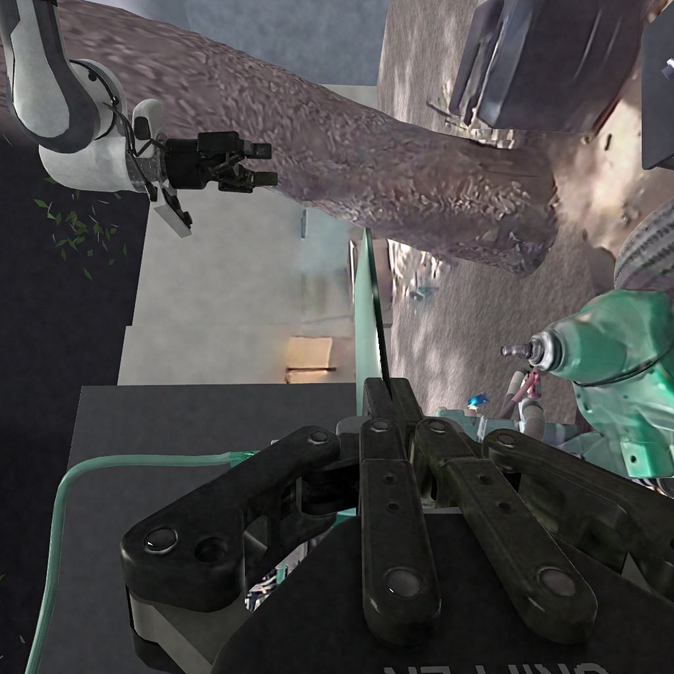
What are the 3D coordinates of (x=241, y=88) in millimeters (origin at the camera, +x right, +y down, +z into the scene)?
(-279, -730, 1273)

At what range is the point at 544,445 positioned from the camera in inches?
4.64

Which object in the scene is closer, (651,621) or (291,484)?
(651,621)

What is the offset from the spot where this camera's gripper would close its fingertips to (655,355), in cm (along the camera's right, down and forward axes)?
(24.1, -1.0, 18.3)

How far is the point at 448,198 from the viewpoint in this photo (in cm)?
138.6

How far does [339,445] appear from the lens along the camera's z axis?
117 millimetres

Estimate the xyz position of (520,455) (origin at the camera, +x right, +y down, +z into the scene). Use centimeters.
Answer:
(4.8, 3.1, 11.3)

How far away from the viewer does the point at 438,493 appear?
0.350 ft

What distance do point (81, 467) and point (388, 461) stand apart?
1902mm

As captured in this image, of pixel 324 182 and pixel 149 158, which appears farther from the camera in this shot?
pixel 324 182

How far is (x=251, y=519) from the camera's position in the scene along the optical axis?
96 millimetres

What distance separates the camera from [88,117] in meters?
0.55

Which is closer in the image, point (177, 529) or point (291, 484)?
point (177, 529)

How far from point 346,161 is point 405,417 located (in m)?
1.33

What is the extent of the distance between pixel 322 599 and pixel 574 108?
4.660 feet

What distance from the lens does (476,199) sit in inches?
54.63

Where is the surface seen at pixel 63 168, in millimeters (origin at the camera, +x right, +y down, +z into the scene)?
(-406, -250, 644)

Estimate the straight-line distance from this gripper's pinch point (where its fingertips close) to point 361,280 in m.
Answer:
0.09

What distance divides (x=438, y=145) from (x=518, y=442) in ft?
4.74

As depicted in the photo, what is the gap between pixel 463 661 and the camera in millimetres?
64

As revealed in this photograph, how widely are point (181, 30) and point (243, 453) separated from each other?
148.4 centimetres

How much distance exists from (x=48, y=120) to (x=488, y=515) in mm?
656

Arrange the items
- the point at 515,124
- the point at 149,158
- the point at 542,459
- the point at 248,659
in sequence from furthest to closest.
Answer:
the point at 515,124 → the point at 149,158 → the point at 542,459 → the point at 248,659

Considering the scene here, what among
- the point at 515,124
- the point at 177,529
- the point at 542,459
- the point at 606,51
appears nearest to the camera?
the point at 177,529

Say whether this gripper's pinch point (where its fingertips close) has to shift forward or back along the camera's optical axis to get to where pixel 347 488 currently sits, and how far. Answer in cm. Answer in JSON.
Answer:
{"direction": "back", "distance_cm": 5.2}

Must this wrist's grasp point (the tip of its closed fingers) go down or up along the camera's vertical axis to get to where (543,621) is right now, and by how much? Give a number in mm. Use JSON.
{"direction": "down", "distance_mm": 19}

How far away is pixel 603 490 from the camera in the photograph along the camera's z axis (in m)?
0.10
